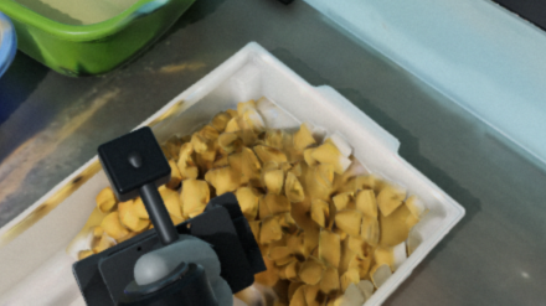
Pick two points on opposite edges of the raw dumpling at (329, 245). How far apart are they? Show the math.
Physical size ≈ 3.3 cm
Endpoints: (329, 231), (329, 266)
Size in pixels = 266 - 231 = 35 px
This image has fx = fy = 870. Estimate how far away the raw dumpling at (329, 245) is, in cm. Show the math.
Distance from the camera = focal length * physical size / size in pixels = 870 * 3.3 / 35 = 82.0 cm
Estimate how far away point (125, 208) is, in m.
0.902
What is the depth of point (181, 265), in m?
0.532
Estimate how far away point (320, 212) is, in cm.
87.1
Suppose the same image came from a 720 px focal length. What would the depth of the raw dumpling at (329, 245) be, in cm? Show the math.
Distance from the camera = focal length * physical size / size in pixels = 720 * 3.3 / 35 = 67.9 cm
